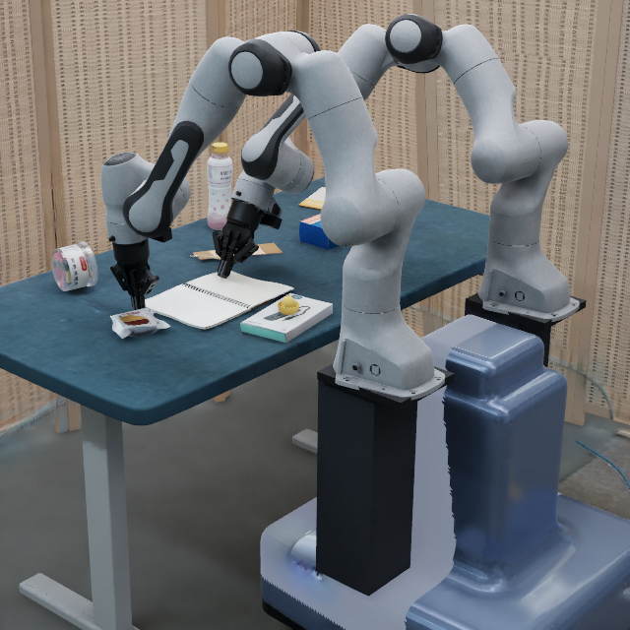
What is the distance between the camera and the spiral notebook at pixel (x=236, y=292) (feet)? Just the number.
10
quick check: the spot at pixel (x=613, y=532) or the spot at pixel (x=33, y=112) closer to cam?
spot at pixel (x=613, y=532)
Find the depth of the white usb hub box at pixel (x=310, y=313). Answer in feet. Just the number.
10
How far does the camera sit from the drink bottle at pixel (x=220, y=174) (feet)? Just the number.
11
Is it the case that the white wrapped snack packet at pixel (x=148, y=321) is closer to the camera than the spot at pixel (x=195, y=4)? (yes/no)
yes
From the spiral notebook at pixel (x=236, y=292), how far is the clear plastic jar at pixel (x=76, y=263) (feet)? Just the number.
1
